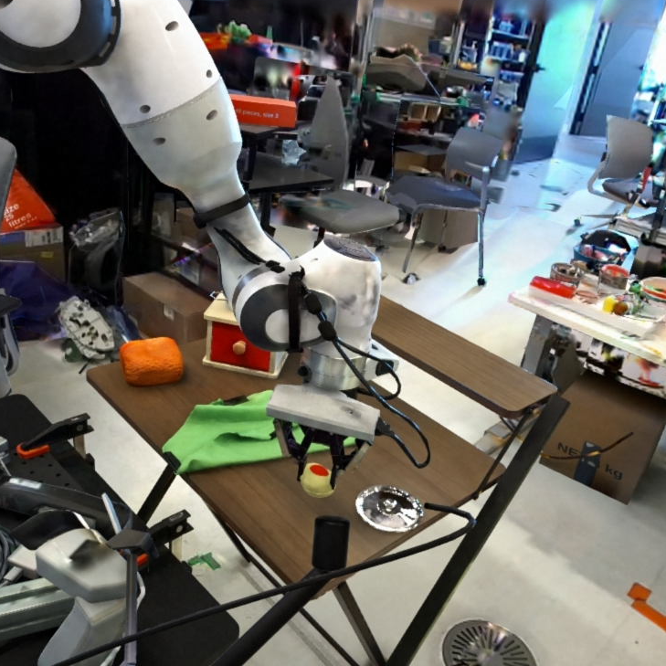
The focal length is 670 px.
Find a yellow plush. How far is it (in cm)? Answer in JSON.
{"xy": [321, 478], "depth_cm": 92.9}
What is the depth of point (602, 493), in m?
2.26
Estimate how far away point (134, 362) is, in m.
1.16
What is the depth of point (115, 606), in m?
0.61
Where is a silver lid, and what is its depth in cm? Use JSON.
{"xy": [380, 501], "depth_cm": 98.7}
